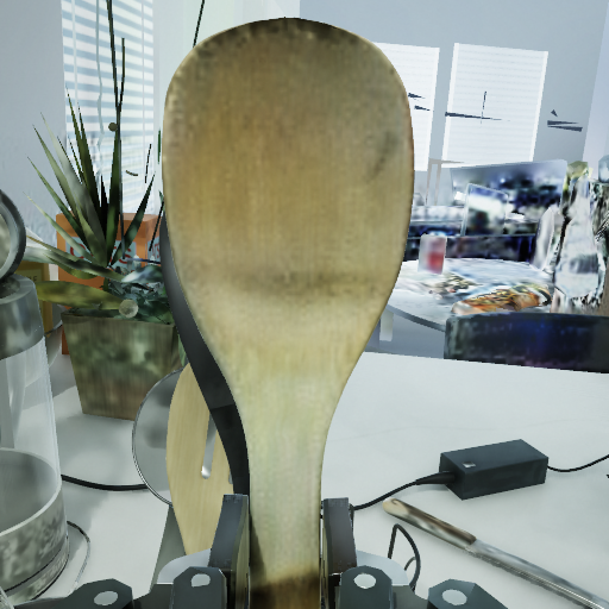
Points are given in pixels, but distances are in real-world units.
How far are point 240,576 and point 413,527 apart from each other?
0.516 m

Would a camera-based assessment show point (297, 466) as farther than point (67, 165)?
No

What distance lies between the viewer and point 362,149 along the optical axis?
0.166 meters

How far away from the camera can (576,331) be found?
1.266m

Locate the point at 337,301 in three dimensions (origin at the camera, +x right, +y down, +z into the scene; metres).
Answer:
(0.008, -0.001, 0.176)

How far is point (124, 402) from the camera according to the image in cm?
82.4

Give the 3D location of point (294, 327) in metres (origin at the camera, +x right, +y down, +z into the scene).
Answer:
(-0.003, 0.006, 0.178)

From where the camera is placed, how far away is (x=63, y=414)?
84.0 cm

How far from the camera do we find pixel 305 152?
0.167m

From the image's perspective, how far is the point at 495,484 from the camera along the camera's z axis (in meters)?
0.712

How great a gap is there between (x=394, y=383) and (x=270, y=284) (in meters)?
0.838

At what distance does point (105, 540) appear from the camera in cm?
60.7

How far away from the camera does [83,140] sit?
0.787 m

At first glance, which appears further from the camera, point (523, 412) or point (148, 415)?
point (523, 412)

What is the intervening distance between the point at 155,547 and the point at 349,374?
48.6 centimetres

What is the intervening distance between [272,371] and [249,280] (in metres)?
0.025
